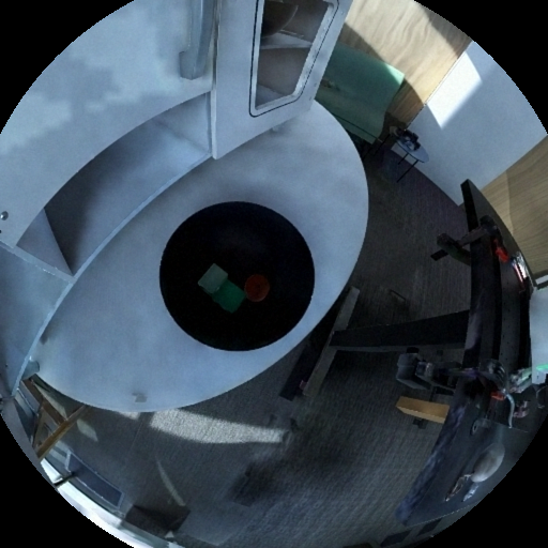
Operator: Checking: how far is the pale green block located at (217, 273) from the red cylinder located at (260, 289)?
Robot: About 2.1 in
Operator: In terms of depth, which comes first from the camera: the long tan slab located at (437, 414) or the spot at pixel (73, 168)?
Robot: The spot at pixel (73, 168)
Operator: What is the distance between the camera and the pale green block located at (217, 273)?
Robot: About 9.5 in
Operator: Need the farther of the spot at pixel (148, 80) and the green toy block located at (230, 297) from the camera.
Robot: The green toy block located at (230, 297)
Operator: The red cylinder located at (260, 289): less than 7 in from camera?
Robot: No
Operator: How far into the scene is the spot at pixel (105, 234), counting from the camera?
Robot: About 7.5 in
